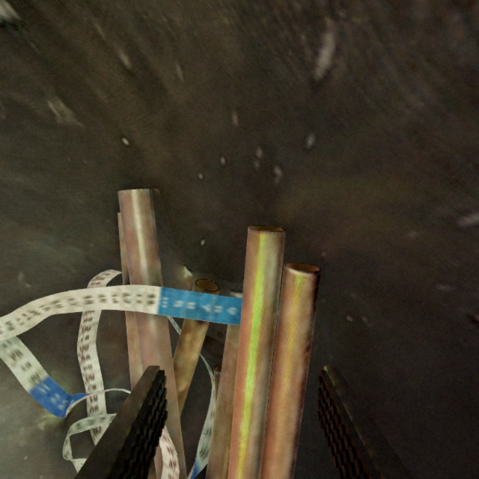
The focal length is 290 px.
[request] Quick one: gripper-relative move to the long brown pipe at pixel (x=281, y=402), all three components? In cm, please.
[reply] Should be 2.2 cm right, 3.3 cm down and 3.6 cm forward.
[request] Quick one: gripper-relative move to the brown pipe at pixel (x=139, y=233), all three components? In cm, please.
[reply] Should be 6.1 cm left, 5.4 cm up and 6.8 cm forward.
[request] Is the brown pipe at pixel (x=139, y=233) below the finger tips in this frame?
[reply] No.
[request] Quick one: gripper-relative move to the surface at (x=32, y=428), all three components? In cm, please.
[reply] Should be 19.2 cm left, 13.6 cm down and 13.8 cm forward.
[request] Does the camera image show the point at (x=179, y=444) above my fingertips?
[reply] No.
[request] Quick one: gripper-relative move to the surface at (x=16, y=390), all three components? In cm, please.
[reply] Should be 20.5 cm left, 9.9 cm down and 14.0 cm forward.
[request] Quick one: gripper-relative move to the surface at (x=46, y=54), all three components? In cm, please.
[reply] Should be 7.1 cm left, 12.6 cm up and 0.7 cm forward.
